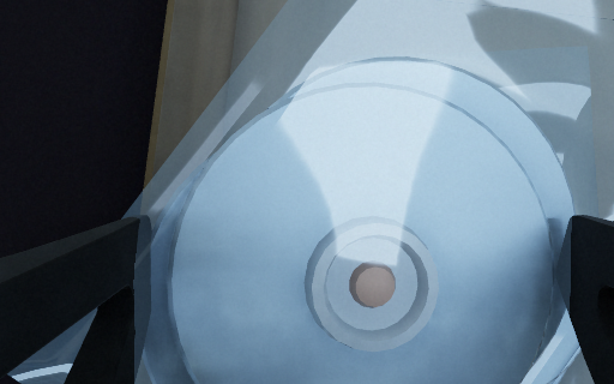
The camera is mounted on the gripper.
Camera distance of the spot at pixel [36, 114]?
about 20.6cm
Report the point-to-point distance between the spot at pixel [85, 4] and the spot at pixel [36, 114].
about 4.7cm
Depth to the spot at pixel [128, 261], please.
about 8.8cm
What's the camera's distance to the spot at pixel [85, 4]?
about 21.0cm
quick q: the spot at pixel [122, 334] farther from cam than the spot at pixel [40, 221]? Reply YES or NO.
NO
